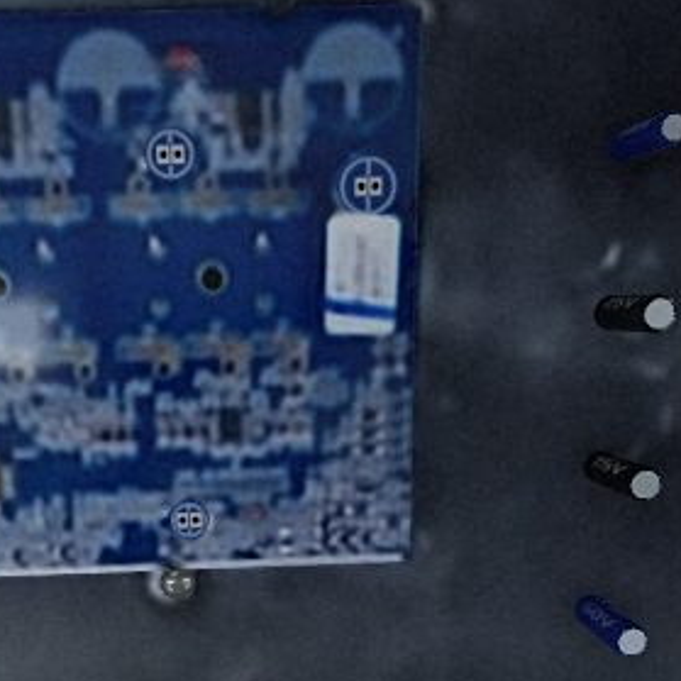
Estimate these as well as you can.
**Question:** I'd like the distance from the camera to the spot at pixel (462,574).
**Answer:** 11.3 cm

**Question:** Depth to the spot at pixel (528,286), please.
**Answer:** 11.2 cm

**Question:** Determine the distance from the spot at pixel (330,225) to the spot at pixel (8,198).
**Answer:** 5.4 cm

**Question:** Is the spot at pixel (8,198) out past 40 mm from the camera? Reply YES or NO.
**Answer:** YES

